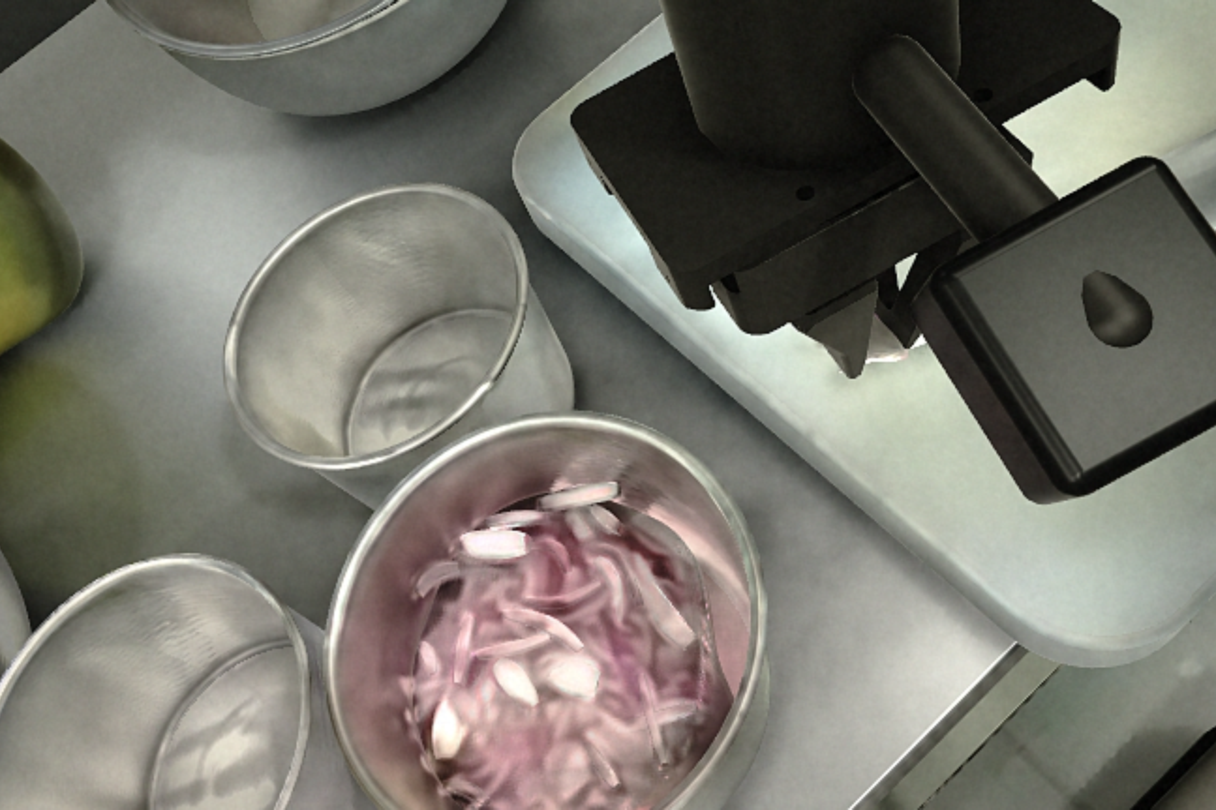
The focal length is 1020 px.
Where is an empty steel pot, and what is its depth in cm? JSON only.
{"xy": [441, 357], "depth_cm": 47.2}
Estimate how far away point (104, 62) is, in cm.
64.9
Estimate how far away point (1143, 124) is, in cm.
40.1
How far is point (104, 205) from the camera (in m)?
0.586
